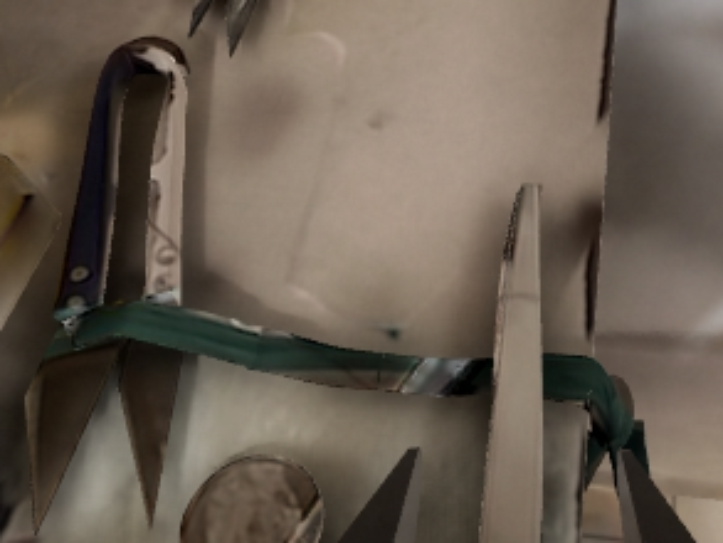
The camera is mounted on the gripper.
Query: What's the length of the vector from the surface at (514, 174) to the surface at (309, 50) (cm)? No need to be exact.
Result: Approximately 7 centimeters
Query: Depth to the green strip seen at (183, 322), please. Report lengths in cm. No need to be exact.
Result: Approximately 16 centimeters
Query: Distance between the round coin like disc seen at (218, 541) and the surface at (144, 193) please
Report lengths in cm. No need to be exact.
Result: Approximately 8 centimeters
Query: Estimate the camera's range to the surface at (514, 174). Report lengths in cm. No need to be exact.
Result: Approximately 18 centimeters
